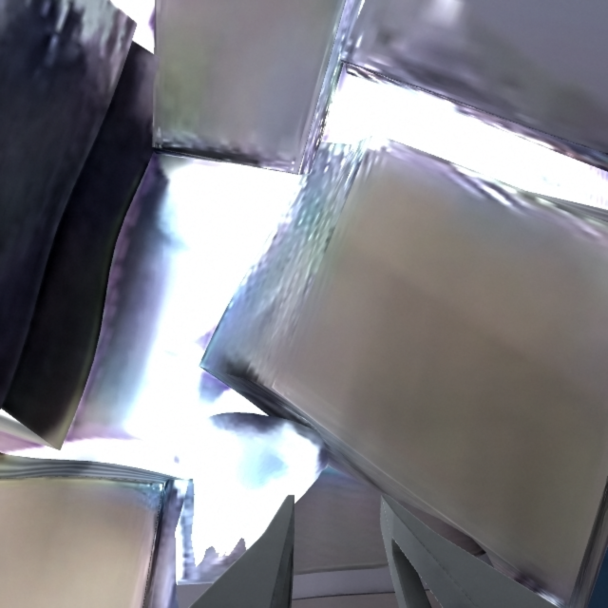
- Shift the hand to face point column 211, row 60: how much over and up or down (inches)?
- left 3.1 inches; up 9.8 inches
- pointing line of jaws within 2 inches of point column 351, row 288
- no
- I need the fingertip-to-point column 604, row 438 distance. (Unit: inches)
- 6.2 inches
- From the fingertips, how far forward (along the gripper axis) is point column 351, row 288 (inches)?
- 2.2 inches
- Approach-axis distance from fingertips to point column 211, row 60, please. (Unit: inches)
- 3.8 inches
